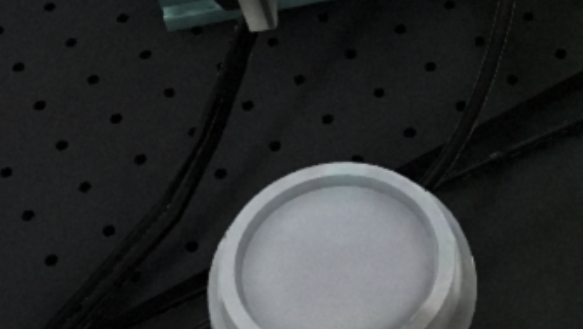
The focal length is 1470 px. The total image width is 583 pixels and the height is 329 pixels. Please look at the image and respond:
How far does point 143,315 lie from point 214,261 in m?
0.106

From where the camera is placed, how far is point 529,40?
2.081 ft

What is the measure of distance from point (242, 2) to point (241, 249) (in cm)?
15.4

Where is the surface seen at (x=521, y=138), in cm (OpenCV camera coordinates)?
(9.7, -1.1, 62.1)

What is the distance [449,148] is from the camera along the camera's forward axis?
0.562 metres

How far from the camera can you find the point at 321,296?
475 mm

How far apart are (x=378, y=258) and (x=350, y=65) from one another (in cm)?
17.6

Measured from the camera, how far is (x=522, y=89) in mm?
620

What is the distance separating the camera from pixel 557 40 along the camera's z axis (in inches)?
24.89

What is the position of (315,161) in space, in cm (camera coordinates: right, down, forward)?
(1.0, -0.1, 61.3)

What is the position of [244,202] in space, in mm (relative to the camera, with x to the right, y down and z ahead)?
(-19, 16, 606)

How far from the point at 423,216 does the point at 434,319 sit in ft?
0.126

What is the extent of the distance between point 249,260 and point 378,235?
0.043 metres

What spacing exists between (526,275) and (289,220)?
0.133 meters

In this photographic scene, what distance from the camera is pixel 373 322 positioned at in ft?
1.532

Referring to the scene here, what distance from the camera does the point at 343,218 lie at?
1.609 feet

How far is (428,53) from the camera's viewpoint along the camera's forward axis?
0.638m

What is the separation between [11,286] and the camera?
0.598 metres
